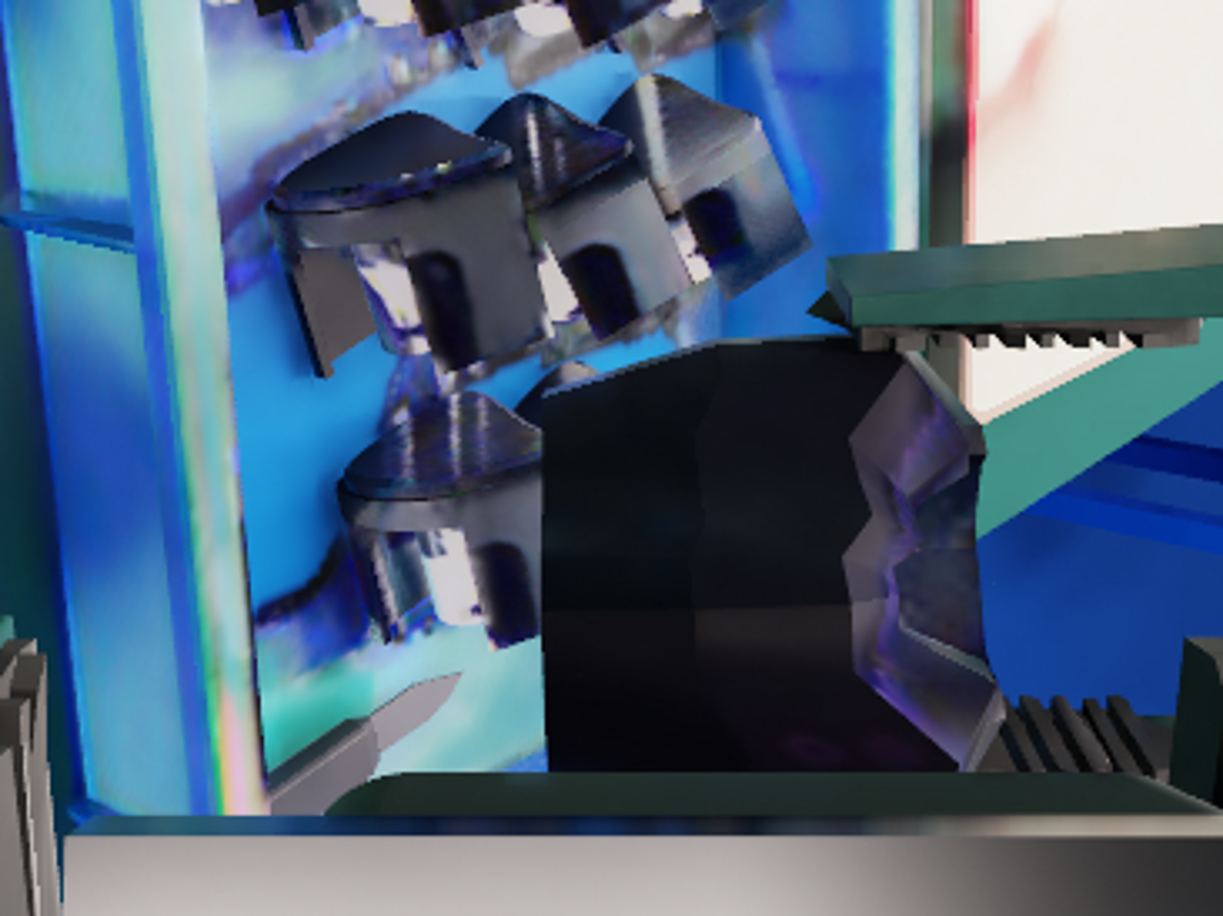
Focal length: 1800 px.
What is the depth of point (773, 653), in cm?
18.2
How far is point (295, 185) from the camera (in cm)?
46.2
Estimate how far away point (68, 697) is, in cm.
44.8
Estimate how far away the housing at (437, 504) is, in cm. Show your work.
True size ≈ 6.0 cm
Edge pixels: (437, 402), (437, 611)
Apparent size = 611 - 402 = 209 px
Distance from the camera = focal length · true size / apparent size = 1800 · 6.0 / 209 = 51.7 cm
